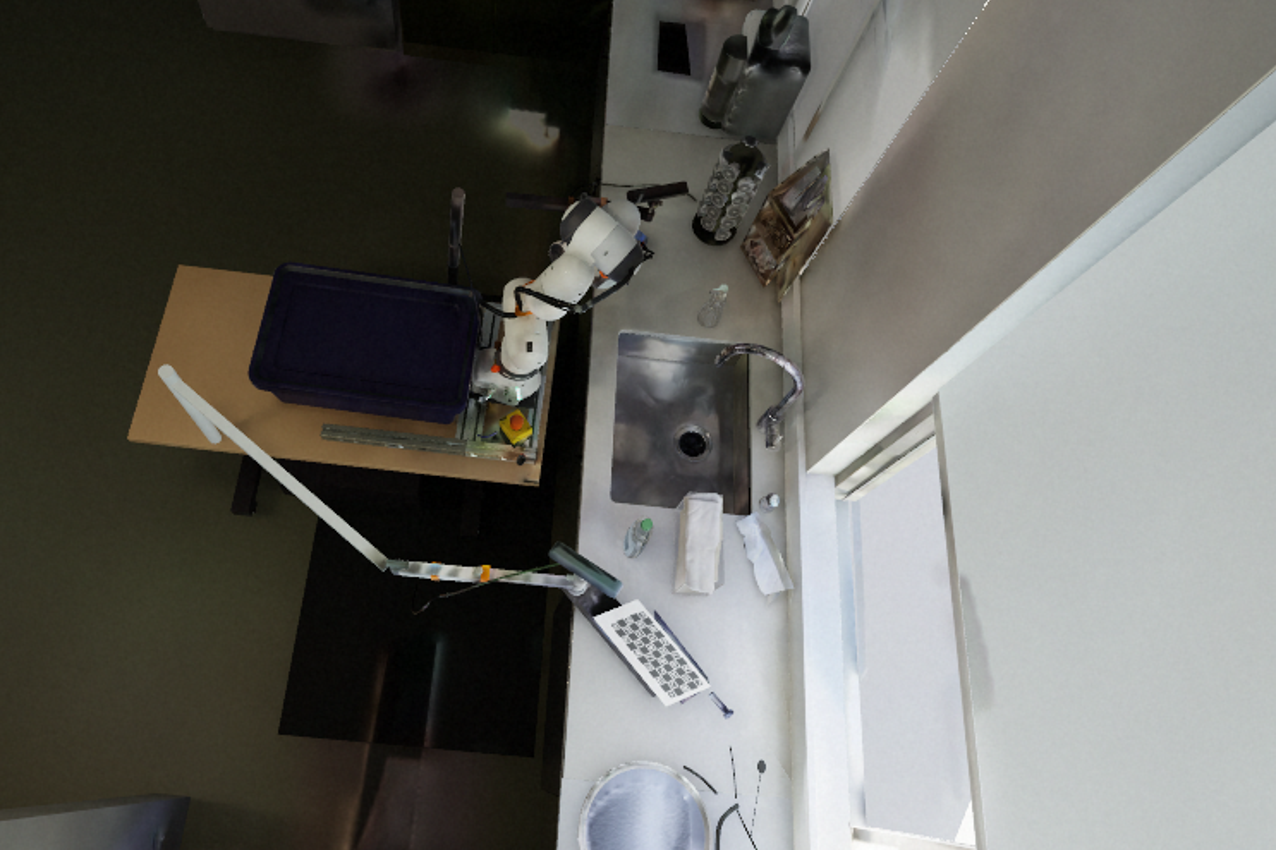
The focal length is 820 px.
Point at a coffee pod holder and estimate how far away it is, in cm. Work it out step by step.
Position in the image: (729, 179)
Opposite edges: (703, 241), (755, 137)
Size in pixels = √((755 − 703)² + (241 − 137)²) = 116 px
Physical size ≈ 36.9 cm
Distance = focal length × physical size ÷ size in pixels = 820 × 36.9 ÷ 116 = 260.8 cm
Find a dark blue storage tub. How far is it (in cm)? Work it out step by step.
Position in the image: (437, 332)
Opposite edges: (261, 323), (475, 353)
Size in pixels = √((475 − 261)² + (353 − 323)²) = 216 px
Physical size ≈ 60.7 cm
Distance = focal length × physical size ÷ size in pixels = 820 × 60.7 ÷ 216 = 230.4 cm
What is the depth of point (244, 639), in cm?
297.0
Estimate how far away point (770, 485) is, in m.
2.396
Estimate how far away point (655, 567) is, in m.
2.284
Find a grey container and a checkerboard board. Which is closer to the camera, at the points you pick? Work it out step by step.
Grey container: at (765, 95), depth ≈ 265.6 cm
Checkerboard board: at (653, 651), depth ≈ 212.2 cm
Comparison: 212.2 < 265.6
Closer to the camera: checkerboard board
